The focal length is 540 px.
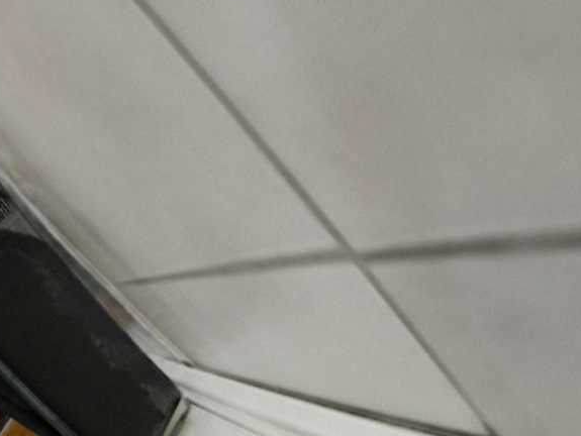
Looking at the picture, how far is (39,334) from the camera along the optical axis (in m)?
0.303

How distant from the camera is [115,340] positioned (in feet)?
1.097

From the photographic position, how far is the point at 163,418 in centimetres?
34.0

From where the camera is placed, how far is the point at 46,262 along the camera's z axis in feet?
1.042

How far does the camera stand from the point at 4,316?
0.292 m

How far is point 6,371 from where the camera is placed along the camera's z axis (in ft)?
0.907

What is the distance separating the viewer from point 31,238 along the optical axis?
0.314 metres

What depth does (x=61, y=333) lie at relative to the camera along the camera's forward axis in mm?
312
